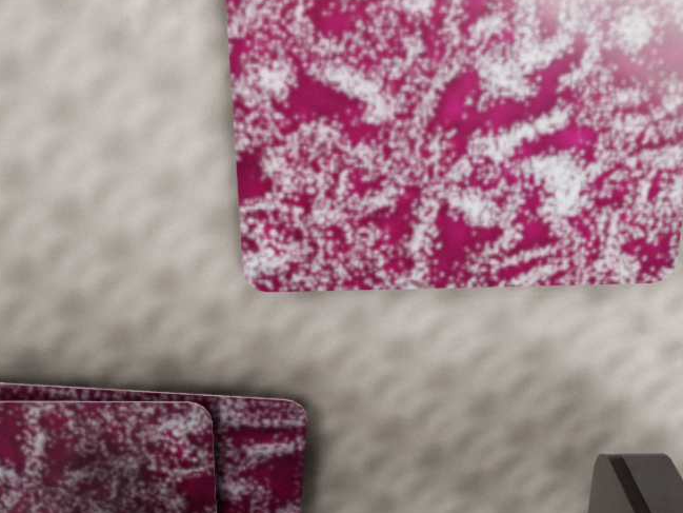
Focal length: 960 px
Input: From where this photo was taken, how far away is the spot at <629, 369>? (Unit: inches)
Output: approximately 5 in
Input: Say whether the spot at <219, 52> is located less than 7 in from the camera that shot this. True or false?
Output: true
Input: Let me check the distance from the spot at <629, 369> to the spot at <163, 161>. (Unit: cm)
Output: approximately 7 cm
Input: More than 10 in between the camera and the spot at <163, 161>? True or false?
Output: false
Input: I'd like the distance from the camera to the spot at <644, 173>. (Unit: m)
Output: approximately 0.12 m
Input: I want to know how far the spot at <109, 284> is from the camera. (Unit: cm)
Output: approximately 13 cm
